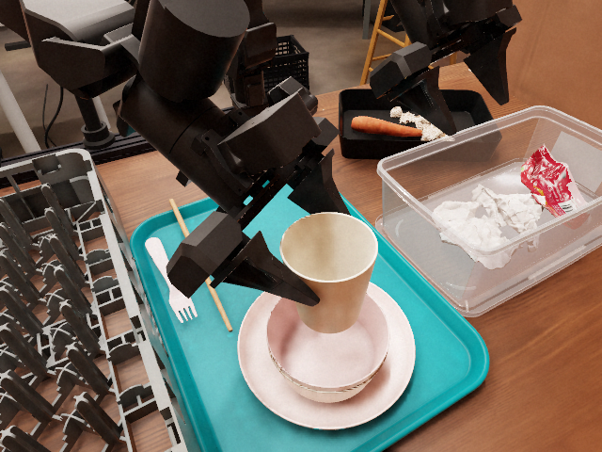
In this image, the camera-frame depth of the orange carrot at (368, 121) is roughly 756 mm.
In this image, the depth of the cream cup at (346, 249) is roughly 369 mm.
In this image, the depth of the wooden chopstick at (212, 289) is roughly 506 mm.
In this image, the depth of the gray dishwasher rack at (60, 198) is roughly 615 mm.
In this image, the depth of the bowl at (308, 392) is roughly 376 mm.
